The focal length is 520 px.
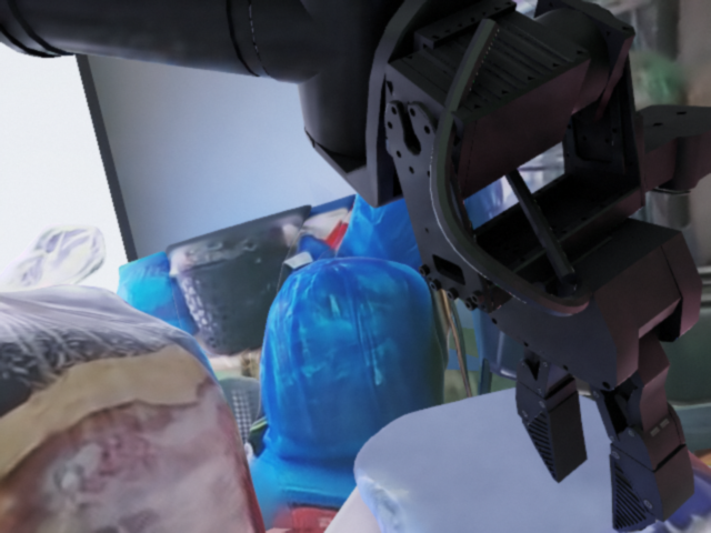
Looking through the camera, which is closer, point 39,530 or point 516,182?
point 516,182

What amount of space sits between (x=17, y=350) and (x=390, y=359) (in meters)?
0.83

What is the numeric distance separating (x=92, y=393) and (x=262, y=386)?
90.2 centimetres

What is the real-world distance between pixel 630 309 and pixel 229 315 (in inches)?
66.55

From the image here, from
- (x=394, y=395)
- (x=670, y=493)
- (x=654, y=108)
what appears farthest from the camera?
(x=394, y=395)

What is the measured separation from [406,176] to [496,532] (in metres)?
0.29

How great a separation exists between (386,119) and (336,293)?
975 mm

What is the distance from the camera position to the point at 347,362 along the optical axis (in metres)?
1.12

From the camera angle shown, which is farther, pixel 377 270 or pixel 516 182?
pixel 377 270

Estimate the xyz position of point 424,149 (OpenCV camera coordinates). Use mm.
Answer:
(25, -42, 185)

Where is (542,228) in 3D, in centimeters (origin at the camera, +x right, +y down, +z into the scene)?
(7.9, -1.6, 21.7)

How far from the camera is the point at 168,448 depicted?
397mm

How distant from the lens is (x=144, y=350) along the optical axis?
1.415ft

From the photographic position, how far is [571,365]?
236 mm

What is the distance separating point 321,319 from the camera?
3.789ft

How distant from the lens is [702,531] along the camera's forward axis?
346 mm

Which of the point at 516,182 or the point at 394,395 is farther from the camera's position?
the point at 394,395

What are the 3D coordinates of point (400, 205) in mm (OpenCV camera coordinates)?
(127, -171, 1467)

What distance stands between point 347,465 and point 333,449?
0.04m

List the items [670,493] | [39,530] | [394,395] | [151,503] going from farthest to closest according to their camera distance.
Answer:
[394,395] → [151,503] → [39,530] → [670,493]

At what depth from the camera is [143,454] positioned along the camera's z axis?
0.38 m

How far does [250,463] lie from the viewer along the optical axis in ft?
3.83

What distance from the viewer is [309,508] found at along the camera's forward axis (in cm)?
107.5
